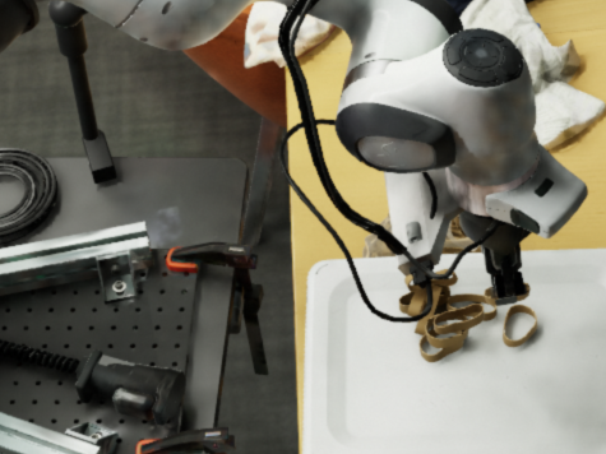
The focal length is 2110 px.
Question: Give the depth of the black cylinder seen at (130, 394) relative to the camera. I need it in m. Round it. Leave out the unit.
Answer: 2.3

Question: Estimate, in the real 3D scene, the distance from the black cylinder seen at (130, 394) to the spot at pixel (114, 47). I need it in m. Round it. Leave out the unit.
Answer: 1.6

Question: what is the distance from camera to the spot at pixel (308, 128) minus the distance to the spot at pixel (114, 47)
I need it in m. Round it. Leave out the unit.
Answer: -1.9

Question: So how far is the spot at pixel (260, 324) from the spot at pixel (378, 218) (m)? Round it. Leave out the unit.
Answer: 0.9

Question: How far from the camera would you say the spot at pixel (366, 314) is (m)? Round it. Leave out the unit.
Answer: 2.2

